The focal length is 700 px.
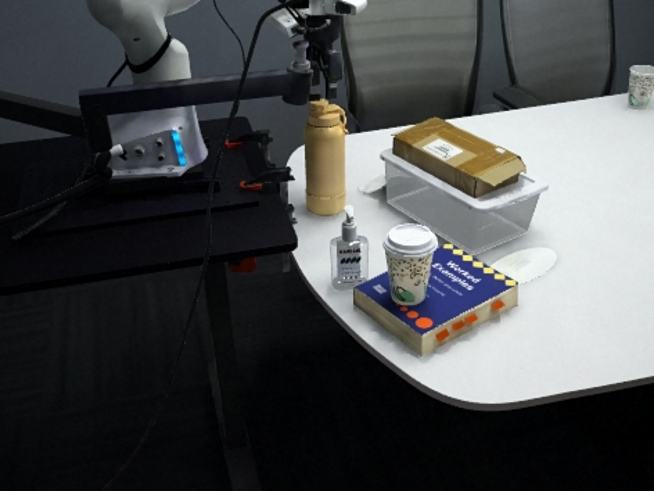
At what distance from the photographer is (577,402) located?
6.828ft

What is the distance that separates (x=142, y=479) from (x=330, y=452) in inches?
20.34

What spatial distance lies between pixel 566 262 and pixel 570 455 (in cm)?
77.0

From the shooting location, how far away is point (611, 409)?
1916 millimetres

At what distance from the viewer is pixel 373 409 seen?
2081 mm

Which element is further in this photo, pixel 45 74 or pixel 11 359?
pixel 45 74

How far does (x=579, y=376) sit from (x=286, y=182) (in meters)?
0.65

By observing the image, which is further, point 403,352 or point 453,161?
point 453,161

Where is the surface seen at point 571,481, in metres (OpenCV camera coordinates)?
(0.641, 0.620, 1.855)

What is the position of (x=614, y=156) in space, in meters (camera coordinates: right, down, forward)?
(0.745, -0.232, 1.826)

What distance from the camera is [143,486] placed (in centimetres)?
185.6

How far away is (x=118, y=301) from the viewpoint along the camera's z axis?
255.6cm

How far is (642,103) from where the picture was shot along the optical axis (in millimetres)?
2076

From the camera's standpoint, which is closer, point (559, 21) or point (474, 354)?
point (474, 354)

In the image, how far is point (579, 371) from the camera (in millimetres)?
1145

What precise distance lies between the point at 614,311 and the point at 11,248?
1088 mm

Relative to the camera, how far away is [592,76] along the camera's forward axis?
2682 millimetres
